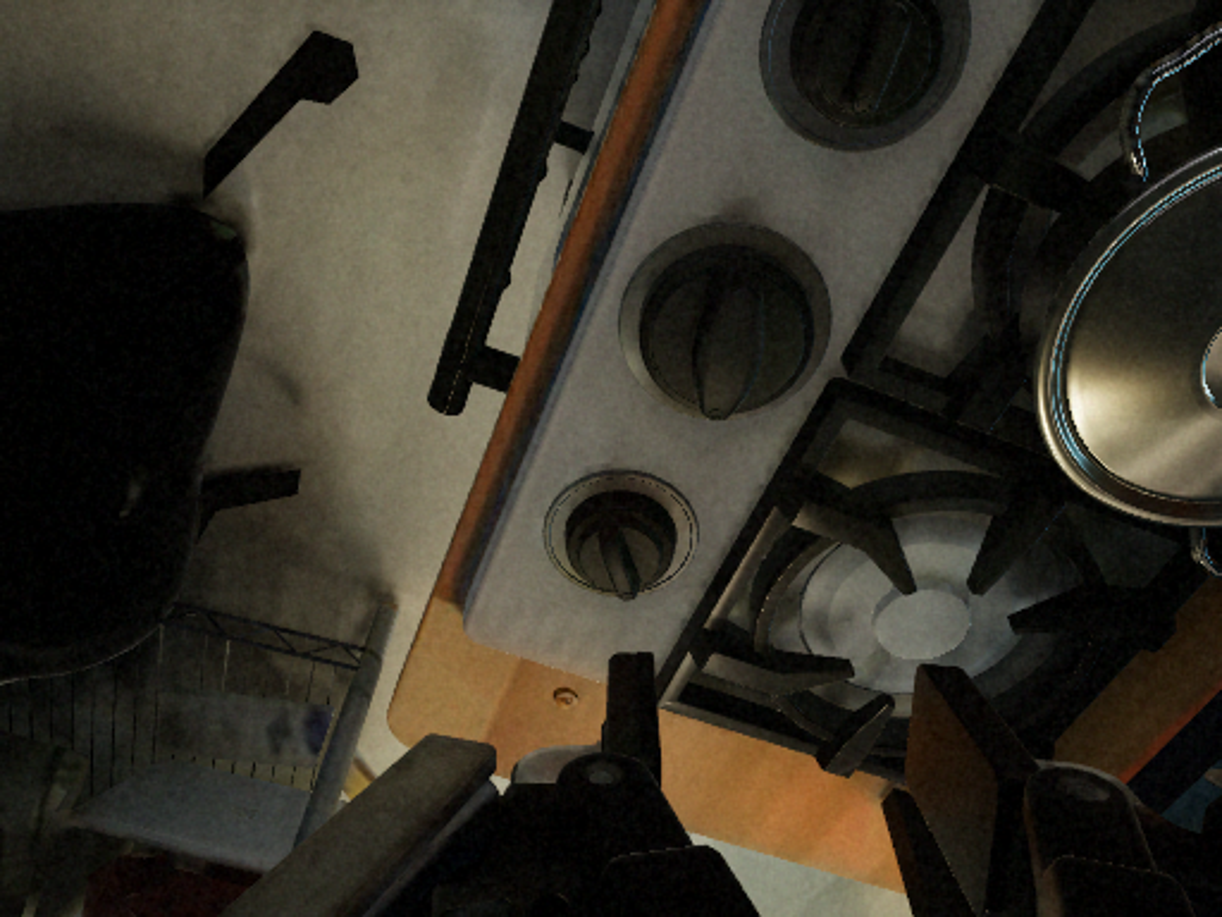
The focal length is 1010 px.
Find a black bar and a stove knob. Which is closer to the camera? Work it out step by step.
Black bar: at (473, 357), depth ≈ 38.2 cm
Stove knob: at (628, 524), depth ≈ 31.0 cm
Compare the depths: 31.0 < 38.2
Closer: stove knob
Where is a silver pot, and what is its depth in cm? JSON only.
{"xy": [1139, 161], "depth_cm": 20.8}
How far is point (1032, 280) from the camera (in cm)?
24.7
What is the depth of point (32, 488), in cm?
84.0
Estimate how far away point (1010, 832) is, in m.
0.13
